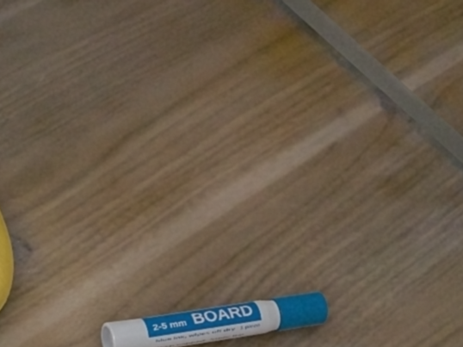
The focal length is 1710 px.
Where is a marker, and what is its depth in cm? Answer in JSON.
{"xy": [157, 331], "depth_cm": 85.9}
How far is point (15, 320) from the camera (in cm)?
86.3
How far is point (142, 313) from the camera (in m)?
0.884
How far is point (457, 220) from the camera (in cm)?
97.3
